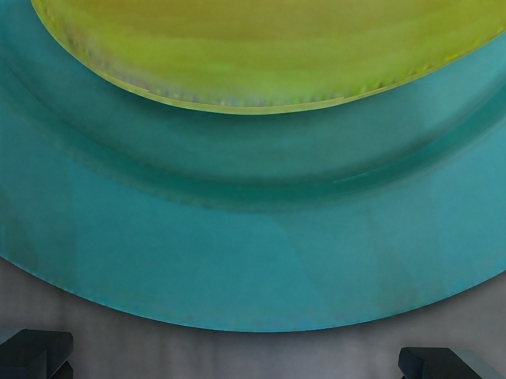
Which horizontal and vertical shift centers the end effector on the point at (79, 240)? Left by 1.5in / up by 1.1in.
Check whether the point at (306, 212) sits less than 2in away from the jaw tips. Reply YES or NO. YES.
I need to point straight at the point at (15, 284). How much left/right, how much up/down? Left by 2.5in / up by 0.5in.
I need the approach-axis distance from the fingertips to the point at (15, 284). 0.8in.
